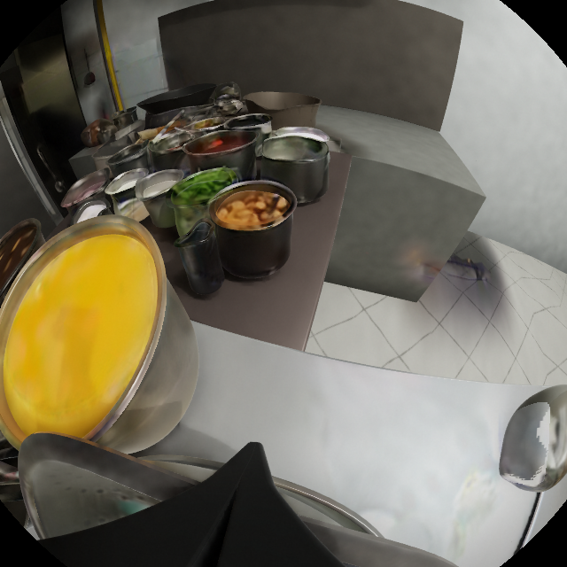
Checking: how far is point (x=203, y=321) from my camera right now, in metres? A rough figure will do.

Approximately 0.37 m.

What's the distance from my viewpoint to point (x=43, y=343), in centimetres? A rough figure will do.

Roughly 12 cm.

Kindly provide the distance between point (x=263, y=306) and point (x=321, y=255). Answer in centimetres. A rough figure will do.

It comes to 15 cm.

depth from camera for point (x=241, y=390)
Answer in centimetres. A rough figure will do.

Somewhere near 21 cm.

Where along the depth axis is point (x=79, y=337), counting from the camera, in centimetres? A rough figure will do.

I'd estimate 12 cm.

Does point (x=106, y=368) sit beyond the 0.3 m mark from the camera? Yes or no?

No

